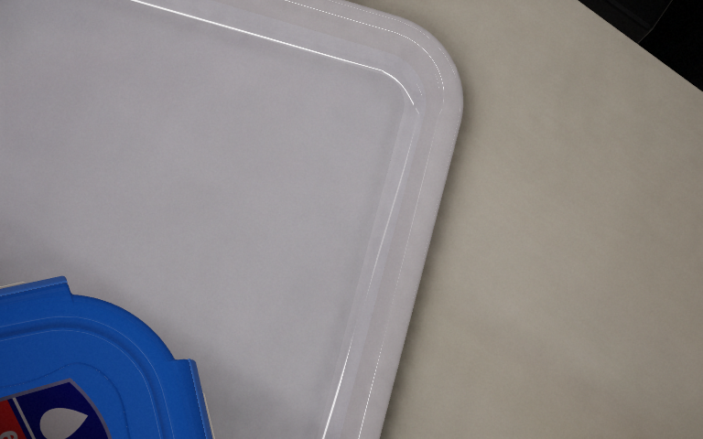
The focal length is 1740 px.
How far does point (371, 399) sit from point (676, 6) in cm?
72.6

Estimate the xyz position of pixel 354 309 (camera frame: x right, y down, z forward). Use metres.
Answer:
(0.001, 0.032, 0.616)

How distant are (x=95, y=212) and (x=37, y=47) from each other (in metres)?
0.063

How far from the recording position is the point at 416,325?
0.621 m

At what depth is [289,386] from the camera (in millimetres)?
609

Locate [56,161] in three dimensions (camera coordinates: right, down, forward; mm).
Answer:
(-104, -20, 610)

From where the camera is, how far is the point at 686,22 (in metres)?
1.269

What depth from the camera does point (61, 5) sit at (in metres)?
0.620

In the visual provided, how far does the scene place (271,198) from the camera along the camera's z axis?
61.9 centimetres

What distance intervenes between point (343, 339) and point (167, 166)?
0.287 feet

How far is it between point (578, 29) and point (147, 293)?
7.40 inches

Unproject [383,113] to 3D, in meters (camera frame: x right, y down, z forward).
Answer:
(0.011, -0.038, 0.630)

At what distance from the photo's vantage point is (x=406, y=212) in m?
0.618

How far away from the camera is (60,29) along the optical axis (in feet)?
2.029

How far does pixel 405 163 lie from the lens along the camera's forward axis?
62.5cm

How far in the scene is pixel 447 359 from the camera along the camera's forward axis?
0.621 m

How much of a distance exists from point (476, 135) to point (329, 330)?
0.091 metres

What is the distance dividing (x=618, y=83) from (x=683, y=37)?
0.671 m
